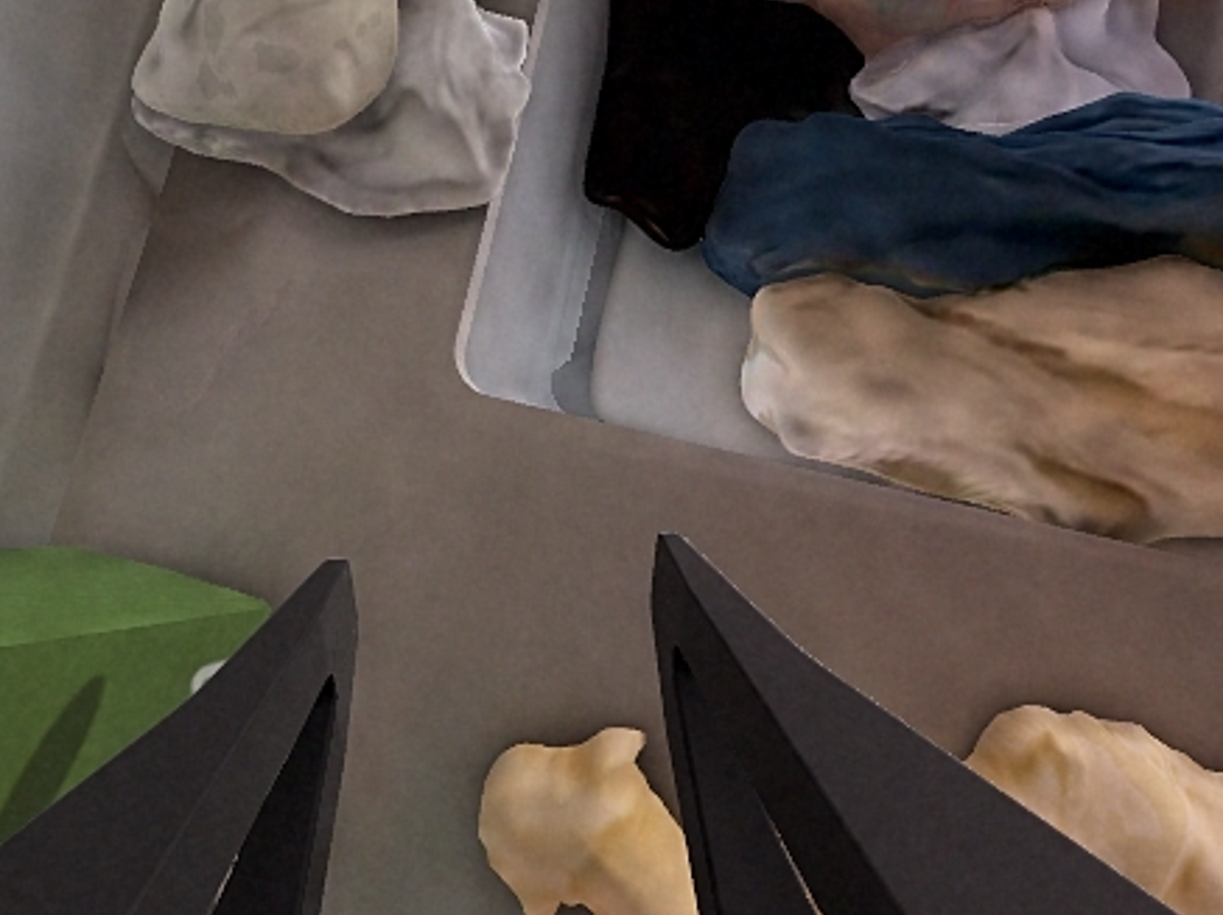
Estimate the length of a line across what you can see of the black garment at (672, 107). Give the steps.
Real span ≈ 14.5 cm
Edge pixels: (588, 201), (770, 0)
Apparent span = √((770 - 588)² + (201 - 0)²) = 271 px
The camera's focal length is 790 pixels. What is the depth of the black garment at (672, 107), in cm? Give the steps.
Depth = focal length · real span / apparent span = 790 · 14.5 / 271 = 42.3 cm
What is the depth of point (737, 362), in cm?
39.2
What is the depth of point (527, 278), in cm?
37.8
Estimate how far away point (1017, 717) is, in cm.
23.9
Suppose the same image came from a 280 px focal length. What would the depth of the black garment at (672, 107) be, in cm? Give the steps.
Depth = focal length · real span / apparent span = 280 · 14.5 / 271 = 15.0 cm
